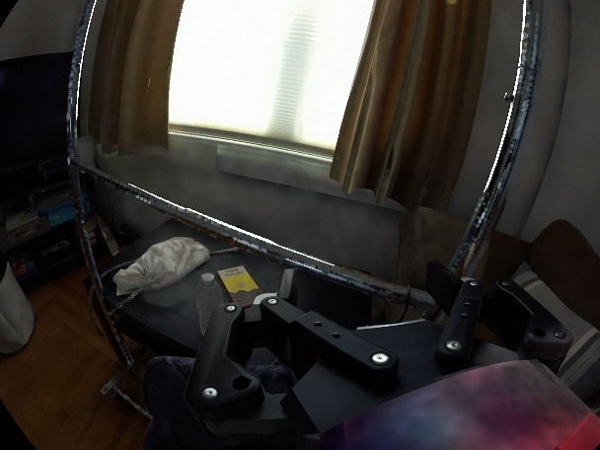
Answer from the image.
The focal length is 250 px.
Which way, and how far, should the hand shift sideways to be centered on the clothes rack at (341, 274)?
Left by 4 mm.

Would a 30 mm advance of the TCP along its approach vector fall short of the clothes rack at (341, 274)?
A: Yes
B: No
A

how far is point (496, 172) in front of gripper along the direction its pointing
12 mm.

Is point (308, 265) within 34 mm of the gripper's line of approach?
A: Yes
B: No
B

How far do I need to slide sideways to line up with point (198, 215)?
A: right by 166 mm
B: left by 166 mm
B

left/right distance from the fingertips to point (496, 172)
A: left by 117 mm
B: right by 117 mm
B

Distance from the jaw tips to point (198, 215) along the approach axis?
A: 53 mm
B: 115 mm
C: 249 mm
D: 538 mm
B

